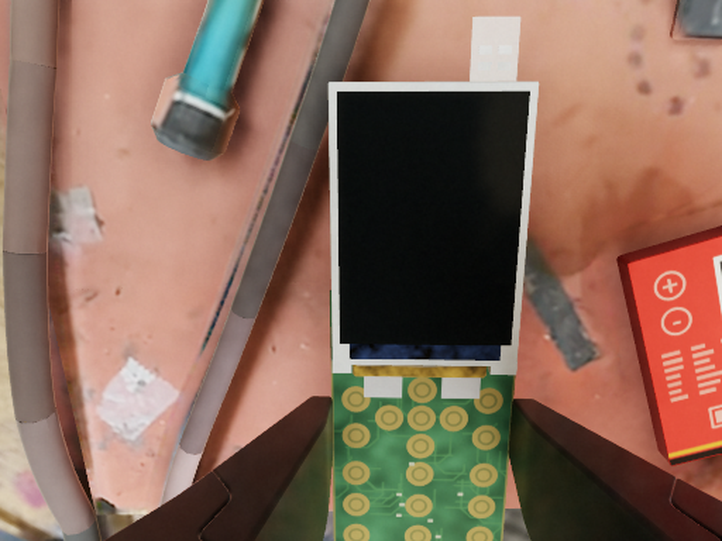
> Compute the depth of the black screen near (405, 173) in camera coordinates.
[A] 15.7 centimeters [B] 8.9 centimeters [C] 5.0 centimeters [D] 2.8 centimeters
B
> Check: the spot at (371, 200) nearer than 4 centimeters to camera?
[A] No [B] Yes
A
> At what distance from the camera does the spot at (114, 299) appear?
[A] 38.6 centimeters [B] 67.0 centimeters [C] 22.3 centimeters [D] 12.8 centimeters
D
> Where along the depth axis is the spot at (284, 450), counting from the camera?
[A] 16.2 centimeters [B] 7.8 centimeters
B
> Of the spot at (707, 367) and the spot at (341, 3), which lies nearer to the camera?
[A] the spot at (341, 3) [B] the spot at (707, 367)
A
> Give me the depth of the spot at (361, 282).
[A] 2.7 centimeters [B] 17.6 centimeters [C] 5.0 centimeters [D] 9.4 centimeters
D
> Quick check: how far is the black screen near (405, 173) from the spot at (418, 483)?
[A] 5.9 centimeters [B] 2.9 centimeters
A
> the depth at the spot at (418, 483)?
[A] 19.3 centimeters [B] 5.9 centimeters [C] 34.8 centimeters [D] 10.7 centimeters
D
